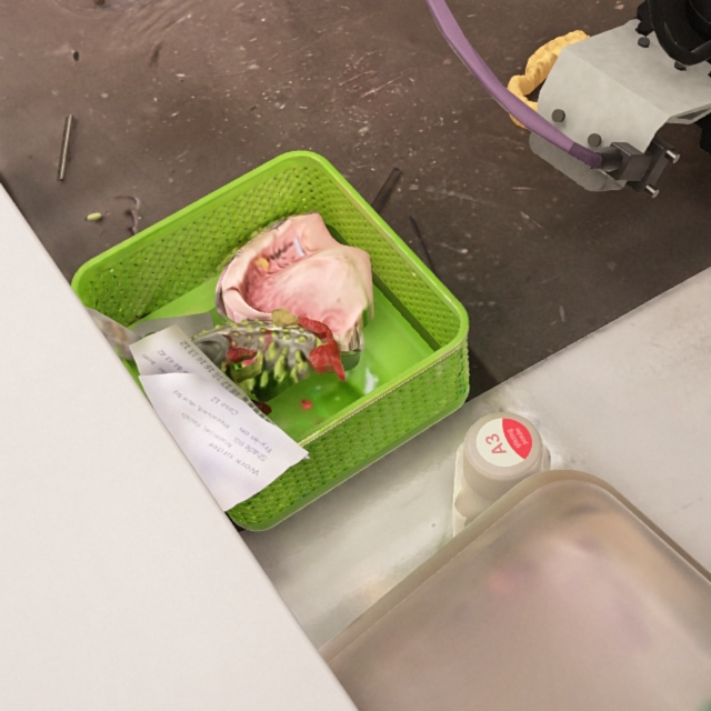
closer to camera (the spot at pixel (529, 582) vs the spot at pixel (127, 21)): spot at pixel (529, 582)
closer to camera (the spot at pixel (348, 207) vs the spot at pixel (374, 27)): spot at pixel (348, 207)
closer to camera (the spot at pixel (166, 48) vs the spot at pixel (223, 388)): spot at pixel (223, 388)
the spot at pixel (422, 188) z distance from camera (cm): 67.3
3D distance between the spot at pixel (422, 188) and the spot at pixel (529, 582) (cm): 27.7
